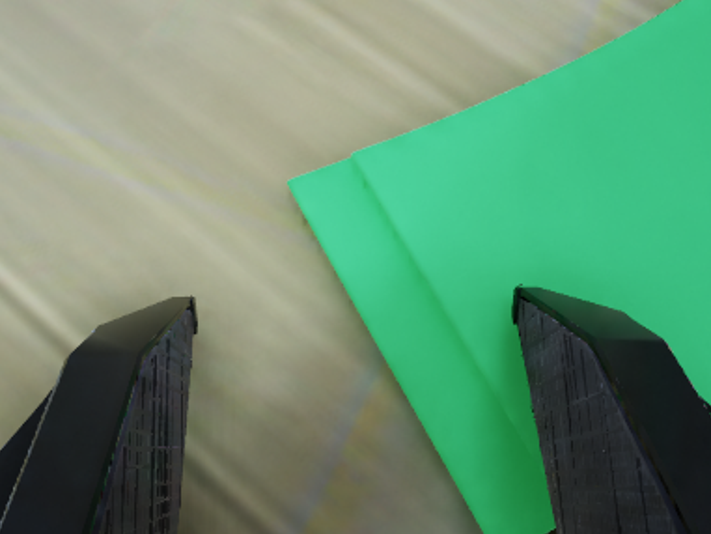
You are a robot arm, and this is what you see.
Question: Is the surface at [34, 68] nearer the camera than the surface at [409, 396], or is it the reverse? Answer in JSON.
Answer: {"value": "surface at [409, 396]"}

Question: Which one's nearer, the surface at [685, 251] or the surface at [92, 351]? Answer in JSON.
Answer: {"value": "surface at [92, 351]"}

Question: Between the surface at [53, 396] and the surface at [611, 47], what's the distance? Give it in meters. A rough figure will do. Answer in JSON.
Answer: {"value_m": 0.10}

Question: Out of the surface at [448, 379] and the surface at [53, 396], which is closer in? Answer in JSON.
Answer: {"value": "surface at [53, 396]"}

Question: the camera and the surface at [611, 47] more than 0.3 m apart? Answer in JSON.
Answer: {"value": false}

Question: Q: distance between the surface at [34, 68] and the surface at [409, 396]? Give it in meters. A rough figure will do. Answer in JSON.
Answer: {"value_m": 0.08}

